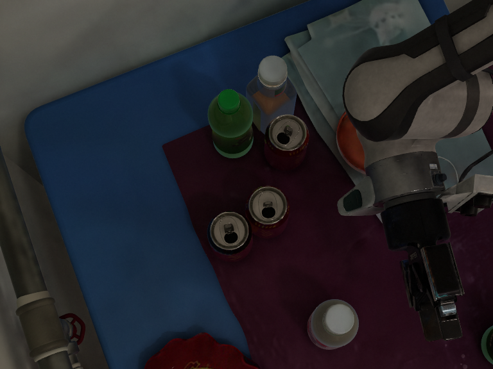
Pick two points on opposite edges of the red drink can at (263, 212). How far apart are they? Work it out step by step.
Real span ≈ 6.4 cm
Endpoints: (245, 212), (289, 212)
Apparent span = 289 - 245 = 44 px
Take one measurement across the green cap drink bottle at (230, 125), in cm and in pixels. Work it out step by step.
Real span ≈ 5.9 cm
Endpoints: (211, 128), (252, 123)
Apparent span = √((252 - 211)² + (128 - 123)²) = 41 px
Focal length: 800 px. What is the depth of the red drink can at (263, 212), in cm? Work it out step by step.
Distance from the camera = focal length × real span / apparent span = 800 × 6.4 / 44 = 116.4 cm
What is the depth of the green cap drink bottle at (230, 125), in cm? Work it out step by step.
Distance from the camera = focal length × real span / apparent span = 800 × 5.9 / 41 = 115.1 cm
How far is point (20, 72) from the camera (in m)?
1.164
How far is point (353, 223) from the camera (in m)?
1.244
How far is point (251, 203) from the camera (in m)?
1.143
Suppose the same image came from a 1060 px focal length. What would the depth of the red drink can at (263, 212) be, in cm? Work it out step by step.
Distance from the camera = focal length × real span / apparent span = 1060 × 6.4 / 44 = 154.2 cm
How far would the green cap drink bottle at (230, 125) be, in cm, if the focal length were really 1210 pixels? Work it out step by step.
Distance from the camera = focal length × real span / apparent span = 1210 × 5.9 / 41 = 174.1 cm
